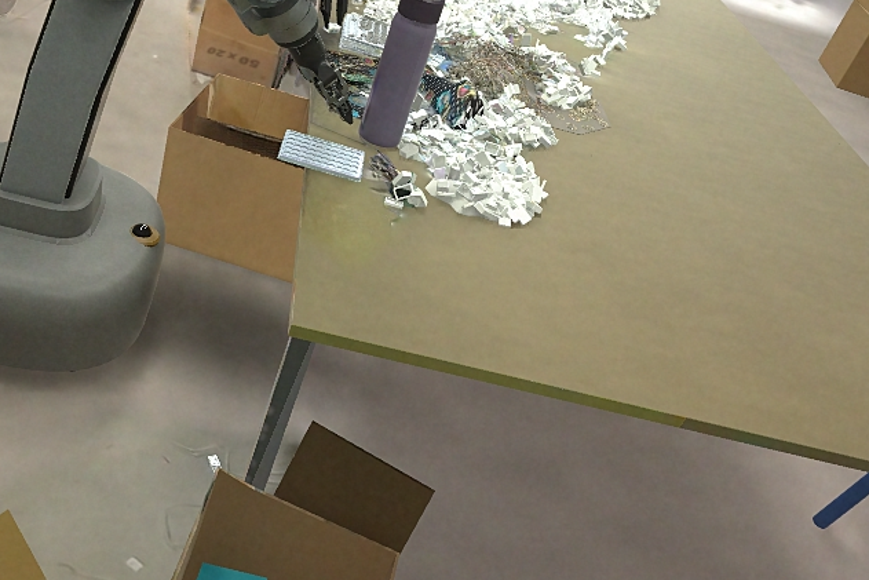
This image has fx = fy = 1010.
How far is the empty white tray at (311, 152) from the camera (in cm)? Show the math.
True span: about 12.9 cm
Edge pixels: (281, 143), (362, 167)
Apparent span = sqrt((362 - 281)^2 + (167 - 143)^2) = 84 px
Depth = focal length * true span / apparent span = 1010 * 12.9 / 84 = 155.1 cm
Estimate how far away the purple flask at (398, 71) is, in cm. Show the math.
True span: about 20.4 cm
Edge pixels: (375, 144), (415, 22)
Apparent span = sqrt((415 - 375)^2 + (144 - 22)^2) = 128 px
Depth = focal length * true span / apparent span = 1010 * 20.4 / 128 = 161.0 cm
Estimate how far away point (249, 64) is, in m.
3.337
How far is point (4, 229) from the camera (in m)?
1.944
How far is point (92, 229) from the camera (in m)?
2.022
